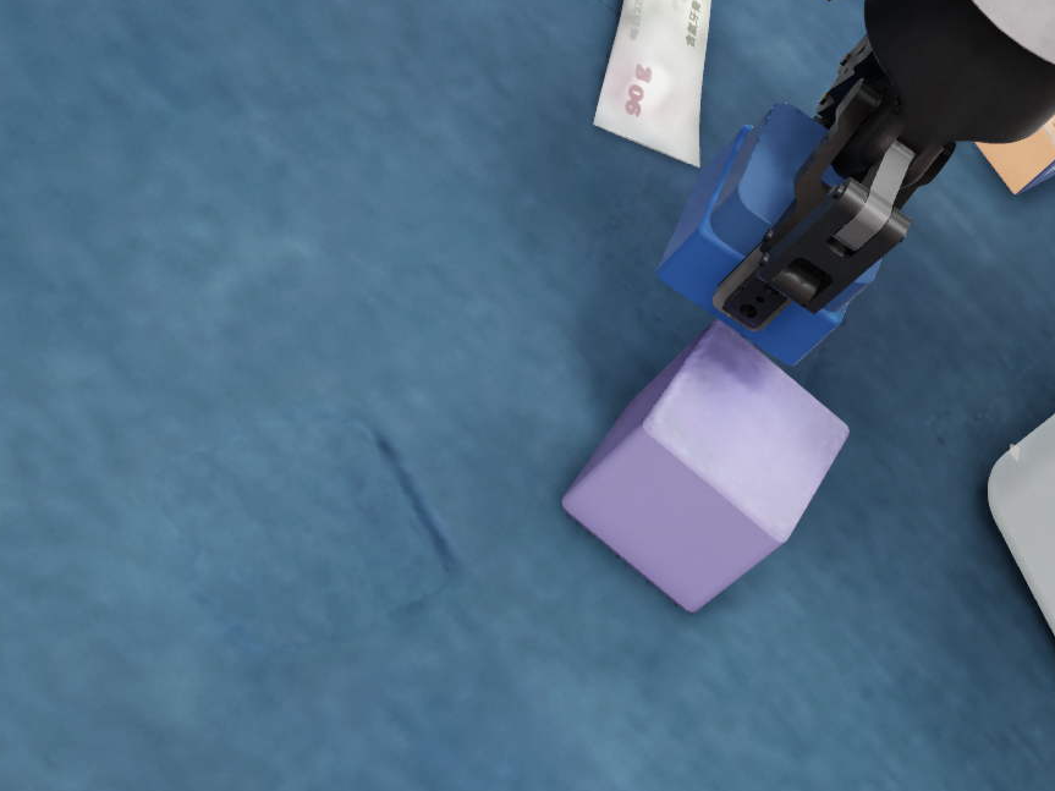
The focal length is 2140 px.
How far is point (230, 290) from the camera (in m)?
0.83
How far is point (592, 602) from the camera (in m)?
0.84
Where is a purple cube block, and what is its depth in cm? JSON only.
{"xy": [701, 477], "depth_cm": 80.0}
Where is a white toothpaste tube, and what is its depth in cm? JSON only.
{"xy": [677, 29], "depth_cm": 99.7}
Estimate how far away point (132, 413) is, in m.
0.78
